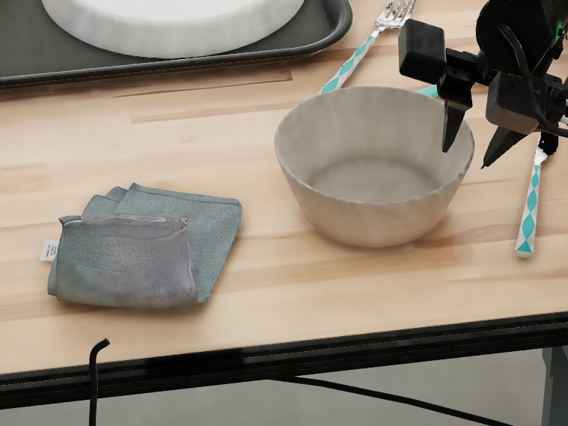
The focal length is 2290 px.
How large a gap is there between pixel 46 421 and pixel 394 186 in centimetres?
111.8

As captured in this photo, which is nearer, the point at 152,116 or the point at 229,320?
the point at 229,320

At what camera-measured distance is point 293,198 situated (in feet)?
6.486

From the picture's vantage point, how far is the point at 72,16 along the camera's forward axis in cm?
217.1

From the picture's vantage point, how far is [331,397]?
3013 millimetres

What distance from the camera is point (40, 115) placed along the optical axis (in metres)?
2.075

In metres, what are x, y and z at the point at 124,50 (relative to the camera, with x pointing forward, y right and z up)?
(2.144, -0.149, 0.152)

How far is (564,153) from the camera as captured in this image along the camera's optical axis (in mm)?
2026

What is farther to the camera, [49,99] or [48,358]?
[49,99]

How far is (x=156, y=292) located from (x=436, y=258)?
243 millimetres

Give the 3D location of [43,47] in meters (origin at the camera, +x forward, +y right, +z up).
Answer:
(2.157, -0.226, 0.155)

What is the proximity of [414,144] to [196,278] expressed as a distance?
24.5 centimetres

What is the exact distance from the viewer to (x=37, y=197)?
6.494 ft

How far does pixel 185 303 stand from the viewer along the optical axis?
1.838 metres

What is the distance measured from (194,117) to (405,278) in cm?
29.2

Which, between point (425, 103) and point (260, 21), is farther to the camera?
point (260, 21)

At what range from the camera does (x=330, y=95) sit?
1.986m

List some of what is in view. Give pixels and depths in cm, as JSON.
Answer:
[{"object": "knife", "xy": [527, 241], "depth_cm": 191.5}, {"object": "fork", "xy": [360, 53], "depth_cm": 213.2}, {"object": "gray cloth napkin", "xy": [125, 255], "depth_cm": 184.0}, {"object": "beige bowl", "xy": [357, 172], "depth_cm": 199.6}]
